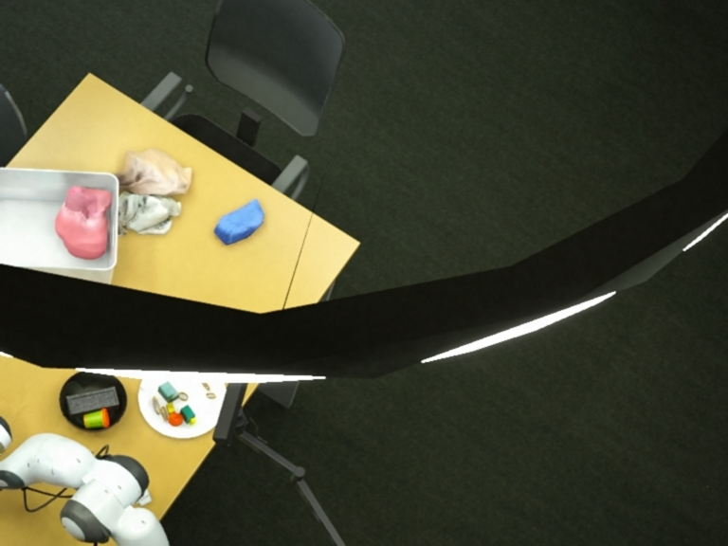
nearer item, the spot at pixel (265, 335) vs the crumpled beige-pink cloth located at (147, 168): the spot at pixel (265, 335)
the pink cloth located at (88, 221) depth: 4.51 m
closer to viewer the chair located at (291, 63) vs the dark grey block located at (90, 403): the dark grey block
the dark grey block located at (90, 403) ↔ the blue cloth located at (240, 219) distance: 0.70 m
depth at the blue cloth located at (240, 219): 4.72 m
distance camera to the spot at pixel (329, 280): 4.70 m
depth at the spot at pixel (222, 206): 4.75 m
